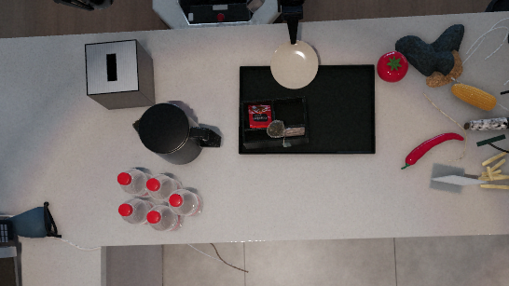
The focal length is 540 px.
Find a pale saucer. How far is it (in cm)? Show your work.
Pixel: (287, 57)
Opposite edges: (270, 64), (317, 64)
Apparent size = 317 - 270 = 47 px
Physical size ≈ 11.7 cm
Distance from the camera = focal length · physical size / apparent size = 540 · 11.7 / 47 = 134.4 cm
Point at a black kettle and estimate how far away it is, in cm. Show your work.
Pixel: (170, 137)
Opposite edges: (160, 157), (189, 117)
Apparent size = √((189 - 160)² + (157 - 117)²) = 49 px
Physical size ≈ 12.3 cm
Distance from the camera = focal length · physical size / apparent size = 540 · 12.3 / 49 = 135.6 cm
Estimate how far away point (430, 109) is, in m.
1.402
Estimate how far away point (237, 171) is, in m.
1.419
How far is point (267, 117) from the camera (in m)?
1.374
